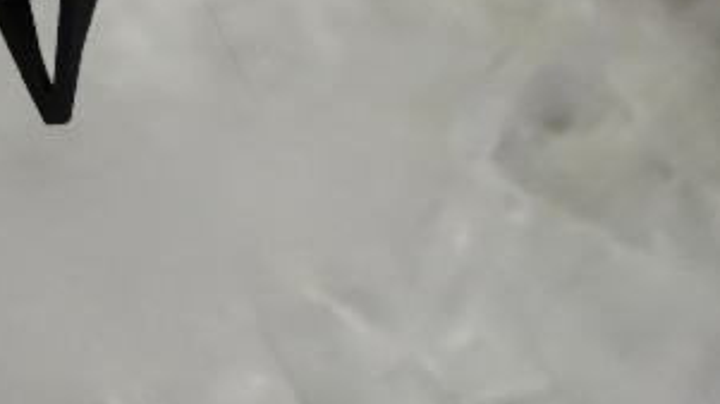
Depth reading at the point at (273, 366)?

Roughly 6.0 feet.

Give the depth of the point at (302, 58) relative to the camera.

Somewhere near 7.1 feet.

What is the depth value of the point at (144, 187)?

Depth: 6.4 feet.

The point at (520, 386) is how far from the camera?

Around 6.2 feet.

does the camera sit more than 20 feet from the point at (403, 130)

No

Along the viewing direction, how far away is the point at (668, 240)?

Estimated at 7.0 feet.

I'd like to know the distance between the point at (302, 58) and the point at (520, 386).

2.3 feet

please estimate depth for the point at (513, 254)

Roughly 6.7 feet from the viewpoint.

